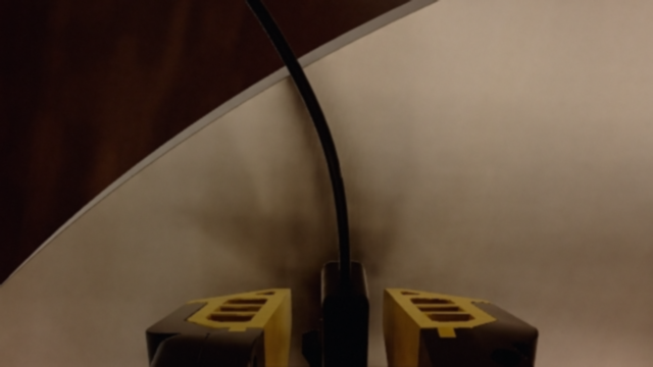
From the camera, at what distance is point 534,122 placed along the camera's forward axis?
0.625 ft

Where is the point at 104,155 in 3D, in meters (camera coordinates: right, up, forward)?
(-0.338, 0.043, 0.986)

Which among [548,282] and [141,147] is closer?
[548,282]

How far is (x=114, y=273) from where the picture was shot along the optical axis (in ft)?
0.69

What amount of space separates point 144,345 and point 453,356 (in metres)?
0.12

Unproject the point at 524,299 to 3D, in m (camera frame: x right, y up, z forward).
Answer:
(0.065, -0.038, 0.211)

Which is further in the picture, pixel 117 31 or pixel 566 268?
pixel 117 31

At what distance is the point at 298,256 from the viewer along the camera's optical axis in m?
0.21

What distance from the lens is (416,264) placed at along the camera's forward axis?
0.679 feet

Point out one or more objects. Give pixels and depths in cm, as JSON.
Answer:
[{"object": "black power cord", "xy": [315, 117], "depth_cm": 17.9}]

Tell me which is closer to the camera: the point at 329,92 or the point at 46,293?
the point at 329,92

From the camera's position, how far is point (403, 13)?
0.18m

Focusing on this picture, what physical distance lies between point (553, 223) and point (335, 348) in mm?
78

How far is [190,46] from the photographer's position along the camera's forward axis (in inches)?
36.62

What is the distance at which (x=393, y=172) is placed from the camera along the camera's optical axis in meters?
0.20

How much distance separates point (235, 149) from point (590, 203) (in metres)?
0.11

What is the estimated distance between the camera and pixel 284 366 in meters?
0.18

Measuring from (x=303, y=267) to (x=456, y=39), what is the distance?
0.09m
